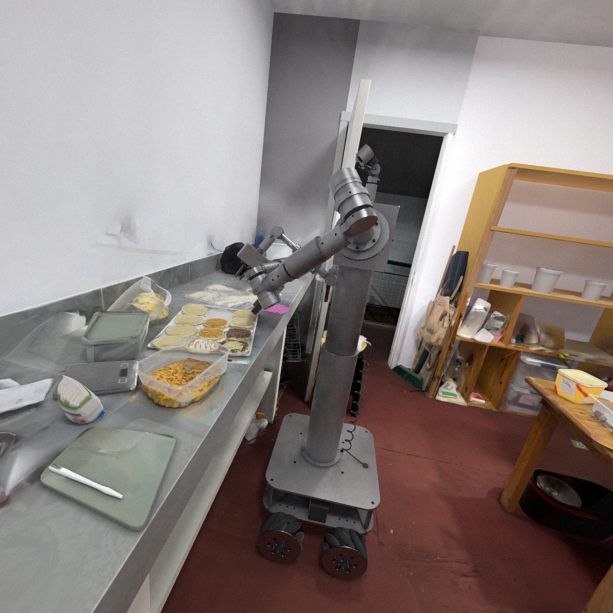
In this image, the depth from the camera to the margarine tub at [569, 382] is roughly 51 inches.
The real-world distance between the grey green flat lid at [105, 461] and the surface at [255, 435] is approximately 55 inches.
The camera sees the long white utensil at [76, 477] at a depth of 19 inches.
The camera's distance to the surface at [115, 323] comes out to 35 inches.
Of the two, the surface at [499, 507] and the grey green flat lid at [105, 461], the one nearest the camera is the grey green flat lid at [105, 461].
